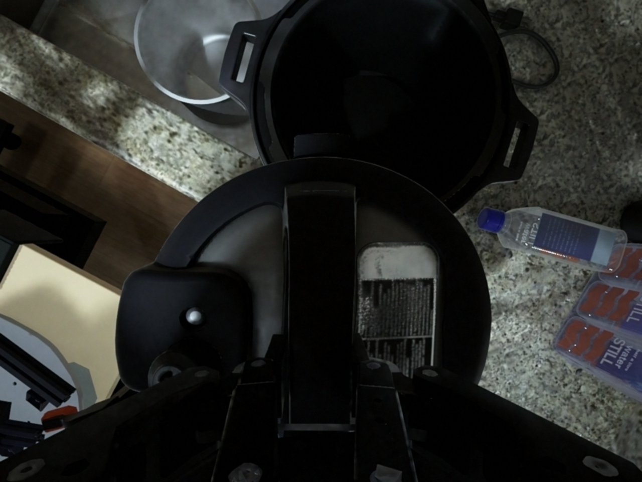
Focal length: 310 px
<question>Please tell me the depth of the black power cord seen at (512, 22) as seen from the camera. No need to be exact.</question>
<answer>Around 17 inches.</answer>
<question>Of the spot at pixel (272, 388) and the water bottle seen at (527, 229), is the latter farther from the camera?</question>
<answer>Yes.</answer>
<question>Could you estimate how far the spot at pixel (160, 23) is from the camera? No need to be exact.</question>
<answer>Around 20 inches.</answer>
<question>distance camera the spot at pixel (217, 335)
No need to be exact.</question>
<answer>Around 7 inches.</answer>
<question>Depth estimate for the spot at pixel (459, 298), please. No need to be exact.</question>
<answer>Around 8 inches.</answer>
